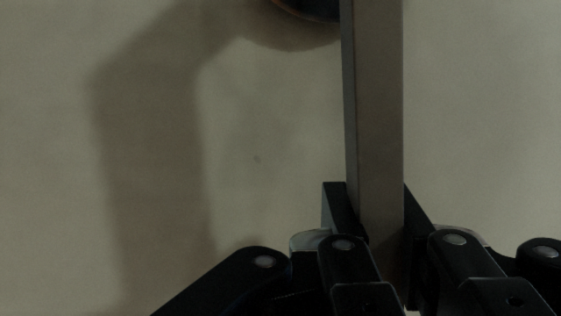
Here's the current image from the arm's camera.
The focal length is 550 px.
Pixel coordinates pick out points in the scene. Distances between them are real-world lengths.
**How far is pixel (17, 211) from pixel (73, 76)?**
around 5.7 cm

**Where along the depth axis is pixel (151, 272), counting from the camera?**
around 21.7 cm

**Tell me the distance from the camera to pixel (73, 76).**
around 19.0 cm

